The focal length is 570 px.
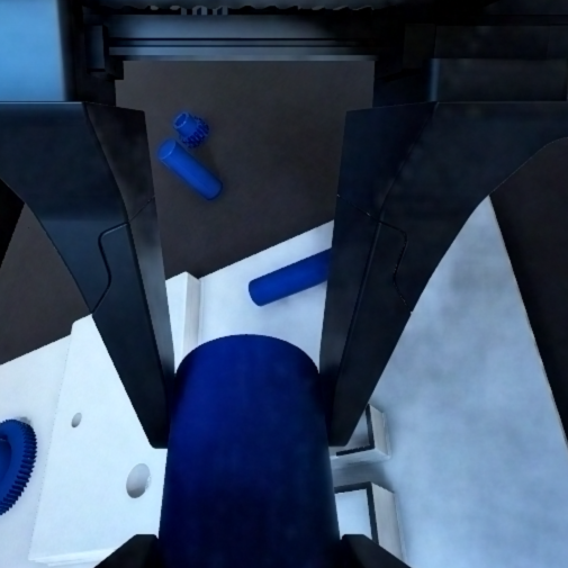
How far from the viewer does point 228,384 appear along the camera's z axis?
0.363 feet

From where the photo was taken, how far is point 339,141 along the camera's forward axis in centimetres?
34.3

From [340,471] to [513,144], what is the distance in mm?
182

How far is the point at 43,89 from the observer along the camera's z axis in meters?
0.082

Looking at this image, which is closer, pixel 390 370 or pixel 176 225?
pixel 390 370

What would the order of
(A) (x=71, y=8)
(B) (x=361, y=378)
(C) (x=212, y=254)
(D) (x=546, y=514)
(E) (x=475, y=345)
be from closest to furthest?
(A) (x=71, y=8)
(B) (x=361, y=378)
(D) (x=546, y=514)
(E) (x=475, y=345)
(C) (x=212, y=254)

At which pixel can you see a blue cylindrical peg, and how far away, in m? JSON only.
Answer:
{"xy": [212, 188], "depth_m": 0.381}

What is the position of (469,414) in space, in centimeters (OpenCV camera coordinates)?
(6.9, 4.9, 22.2)

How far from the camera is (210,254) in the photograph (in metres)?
0.363

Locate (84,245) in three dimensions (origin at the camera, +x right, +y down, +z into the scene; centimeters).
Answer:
(-3.5, -0.7, 9.6)

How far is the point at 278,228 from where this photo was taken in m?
0.338

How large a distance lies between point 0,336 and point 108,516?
0.855ft

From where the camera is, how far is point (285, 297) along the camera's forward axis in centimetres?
29.6

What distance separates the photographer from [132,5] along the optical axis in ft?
0.294

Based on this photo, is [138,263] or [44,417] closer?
[138,263]

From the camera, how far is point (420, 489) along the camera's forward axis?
219mm

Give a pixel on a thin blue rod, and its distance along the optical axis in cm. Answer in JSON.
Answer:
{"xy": [299, 271], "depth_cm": 28.3}

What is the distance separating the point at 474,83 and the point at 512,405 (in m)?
0.152

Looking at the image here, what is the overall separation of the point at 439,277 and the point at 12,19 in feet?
0.687
